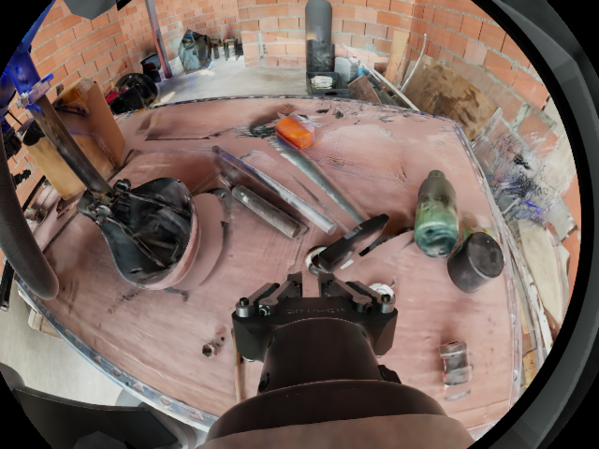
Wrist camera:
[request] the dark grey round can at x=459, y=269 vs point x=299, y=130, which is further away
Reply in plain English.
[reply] The farther one is point x=299, y=130.
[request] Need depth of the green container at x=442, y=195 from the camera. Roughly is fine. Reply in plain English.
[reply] Looks like 26 centimeters.
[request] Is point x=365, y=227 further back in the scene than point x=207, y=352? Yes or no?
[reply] yes
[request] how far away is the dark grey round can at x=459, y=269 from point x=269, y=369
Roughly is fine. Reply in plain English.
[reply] Just about 26 centimeters.
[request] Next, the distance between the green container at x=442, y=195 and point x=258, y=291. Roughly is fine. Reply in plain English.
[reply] About 25 centimeters apart.
